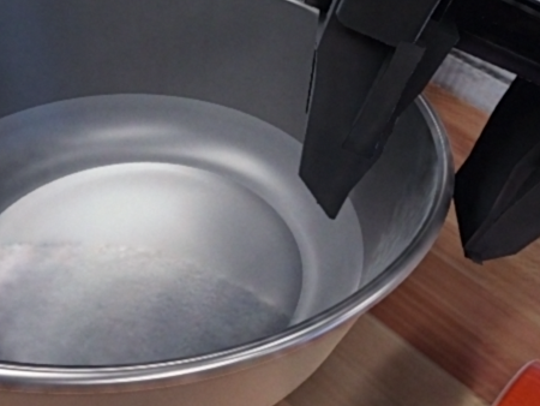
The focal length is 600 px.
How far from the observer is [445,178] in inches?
4.05

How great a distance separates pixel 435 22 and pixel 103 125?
106 millimetres

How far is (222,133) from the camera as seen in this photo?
0.568 feet

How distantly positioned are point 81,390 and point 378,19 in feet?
0.20

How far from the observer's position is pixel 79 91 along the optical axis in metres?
0.17

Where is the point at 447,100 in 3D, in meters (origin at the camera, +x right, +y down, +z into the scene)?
(0.066, -0.038, 0.216)

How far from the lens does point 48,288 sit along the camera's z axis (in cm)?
13.7

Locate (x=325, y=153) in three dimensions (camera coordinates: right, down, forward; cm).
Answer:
(1.0, -0.9, 10.5)

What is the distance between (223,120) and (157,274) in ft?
0.17

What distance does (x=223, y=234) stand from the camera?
0.15 m

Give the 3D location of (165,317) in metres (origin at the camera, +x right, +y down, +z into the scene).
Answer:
(-0.022, 0.025, 0.133)

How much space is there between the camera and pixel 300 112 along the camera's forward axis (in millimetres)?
159

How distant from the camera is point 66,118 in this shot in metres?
0.17

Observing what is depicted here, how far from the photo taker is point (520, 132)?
0.11 m

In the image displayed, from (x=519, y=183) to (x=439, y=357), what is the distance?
0.148 ft

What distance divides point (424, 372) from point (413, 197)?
0.04 metres

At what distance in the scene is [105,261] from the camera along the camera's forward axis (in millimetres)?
144
